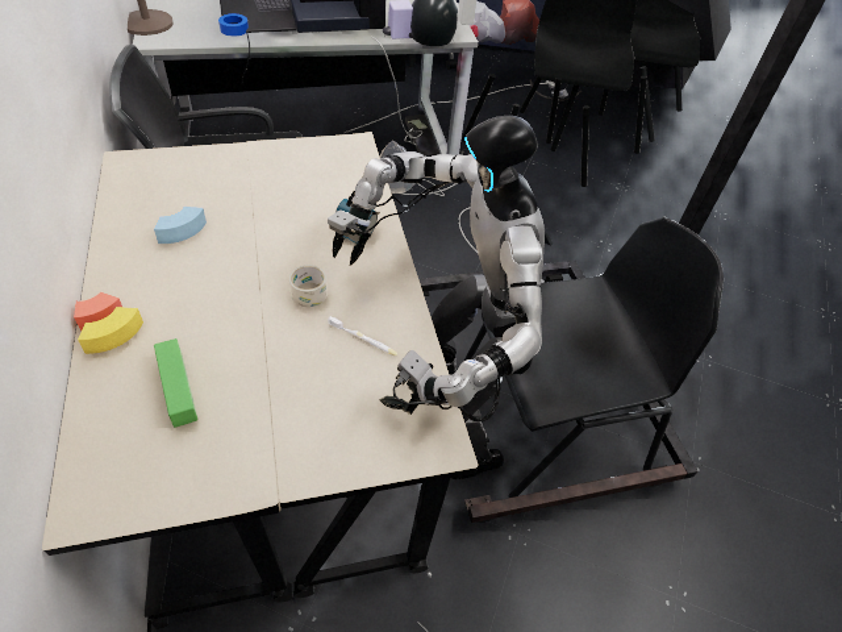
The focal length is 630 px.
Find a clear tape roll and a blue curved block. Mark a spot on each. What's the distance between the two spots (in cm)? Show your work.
Clear tape roll: pixel (321, 295), depth ≈ 151.1 cm
Blue curved block: pixel (186, 228), depth ≈ 161.6 cm
Difference in the image plane ≈ 40.7 cm
Depth difference = 161.6 - 151.1 = 10.5 cm
Distance = √(difference in the image plane² + depth difference²) = √(40.7² + 10.5²) = 42.0 cm
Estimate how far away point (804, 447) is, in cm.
228.9
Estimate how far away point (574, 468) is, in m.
2.163
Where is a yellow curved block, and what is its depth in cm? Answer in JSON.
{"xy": [98, 337], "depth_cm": 135.1}
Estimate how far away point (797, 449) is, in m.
2.279
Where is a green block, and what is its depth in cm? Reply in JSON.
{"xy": [176, 408], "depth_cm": 125.1}
